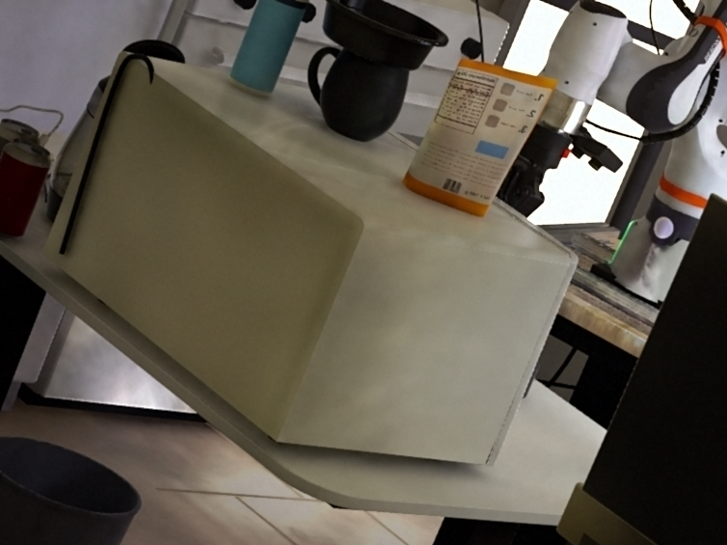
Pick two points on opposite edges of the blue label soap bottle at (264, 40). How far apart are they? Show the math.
True span ≈ 6.0 cm
Opposite edges: (245, 32), (289, 50)
Span in the image = √((289 − 245)² + (50 − 32)²) = 48 px
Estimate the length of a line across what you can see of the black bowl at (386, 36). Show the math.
True span ≈ 14.6 cm
Opposite edges: (324, 8), (429, 53)
Span in the image = √((429 − 324)² + (53 − 8)²) = 114 px
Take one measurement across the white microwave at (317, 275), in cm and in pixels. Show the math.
True span ≈ 64.4 cm
Opposite edges: (72, 175), (536, 365)
Span in the image = √((536 − 72)² + (365 − 175)²) = 501 px
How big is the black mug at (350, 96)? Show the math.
True span ≈ 10.7 cm
Opposite edges: (338, 133), (365, 57)
Span in the image = √((365 − 338)² + (133 − 57)²) = 81 px
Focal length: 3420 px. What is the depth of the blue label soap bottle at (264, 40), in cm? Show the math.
Distance from the camera = focal length × true span ÷ span in the image = 3420 × 6.0 ÷ 48 = 427.5 cm
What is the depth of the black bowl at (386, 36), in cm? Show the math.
Distance from the camera = focal length × true span ÷ span in the image = 3420 × 14.6 ÷ 114 = 438.0 cm
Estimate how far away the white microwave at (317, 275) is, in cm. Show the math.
Distance from the camera = focal length × true span ÷ span in the image = 3420 × 64.4 ÷ 501 = 439.6 cm
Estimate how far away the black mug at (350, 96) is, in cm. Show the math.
Distance from the camera = focal length × true span ÷ span in the image = 3420 × 10.7 ÷ 81 = 451.8 cm
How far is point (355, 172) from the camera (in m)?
4.230
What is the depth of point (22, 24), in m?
5.746
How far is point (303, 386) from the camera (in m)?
4.068
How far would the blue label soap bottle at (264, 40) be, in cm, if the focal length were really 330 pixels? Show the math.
Distance from the camera = focal length × true span ÷ span in the image = 330 × 6.0 ÷ 48 = 41.2 cm
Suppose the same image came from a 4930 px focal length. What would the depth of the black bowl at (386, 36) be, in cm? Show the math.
Distance from the camera = focal length × true span ÷ span in the image = 4930 × 14.6 ÷ 114 = 631.4 cm
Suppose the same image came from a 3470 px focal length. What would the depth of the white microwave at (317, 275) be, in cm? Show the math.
Distance from the camera = focal length × true span ÷ span in the image = 3470 × 64.4 ÷ 501 = 446.0 cm
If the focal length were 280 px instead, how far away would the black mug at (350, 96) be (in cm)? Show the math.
Distance from the camera = focal length × true span ÷ span in the image = 280 × 10.7 ÷ 81 = 37.0 cm
